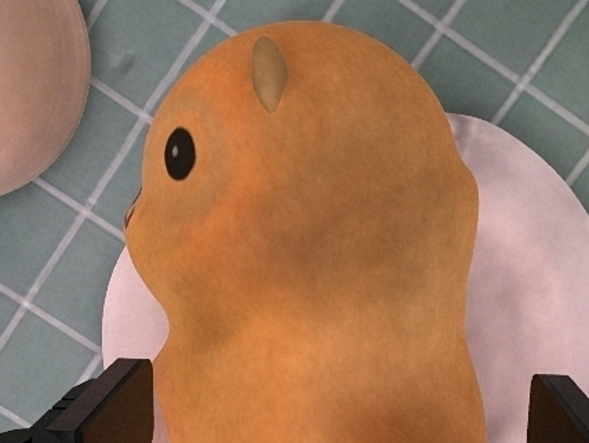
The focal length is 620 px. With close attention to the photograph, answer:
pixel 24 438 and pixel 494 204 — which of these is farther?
pixel 494 204

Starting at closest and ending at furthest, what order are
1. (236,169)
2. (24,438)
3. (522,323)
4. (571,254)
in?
(24,438), (236,169), (571,254), (522,323)

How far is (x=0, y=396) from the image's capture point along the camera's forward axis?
0.277m

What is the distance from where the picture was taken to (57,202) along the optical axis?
26.1cm

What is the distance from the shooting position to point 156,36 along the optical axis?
248 mm

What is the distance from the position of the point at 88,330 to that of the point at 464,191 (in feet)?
0.584

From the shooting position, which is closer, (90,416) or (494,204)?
(90,416)

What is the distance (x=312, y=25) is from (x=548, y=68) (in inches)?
4.71

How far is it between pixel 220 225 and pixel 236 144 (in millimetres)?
20

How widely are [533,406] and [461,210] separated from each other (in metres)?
0.052

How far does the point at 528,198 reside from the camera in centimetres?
22.8

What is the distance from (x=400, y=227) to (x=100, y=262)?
0.509ft

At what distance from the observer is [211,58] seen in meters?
0.162

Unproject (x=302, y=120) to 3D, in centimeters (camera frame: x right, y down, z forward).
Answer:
(0.2, -2.3, 14.3)

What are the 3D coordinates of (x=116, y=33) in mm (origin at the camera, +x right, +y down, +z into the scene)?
(-70, -74, 249)

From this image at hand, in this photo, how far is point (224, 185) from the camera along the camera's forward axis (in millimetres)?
149

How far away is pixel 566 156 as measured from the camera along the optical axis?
245 millimetres

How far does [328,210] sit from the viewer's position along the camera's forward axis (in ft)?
0.490

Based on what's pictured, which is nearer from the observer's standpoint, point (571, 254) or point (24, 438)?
point (24, 438)

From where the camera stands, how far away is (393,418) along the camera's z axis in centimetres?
16.1

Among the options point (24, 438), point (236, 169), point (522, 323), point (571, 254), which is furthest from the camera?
point (522, 323)

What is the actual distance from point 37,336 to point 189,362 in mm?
129

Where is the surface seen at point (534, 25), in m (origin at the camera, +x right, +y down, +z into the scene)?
(0.093, -0.076, 0.238)
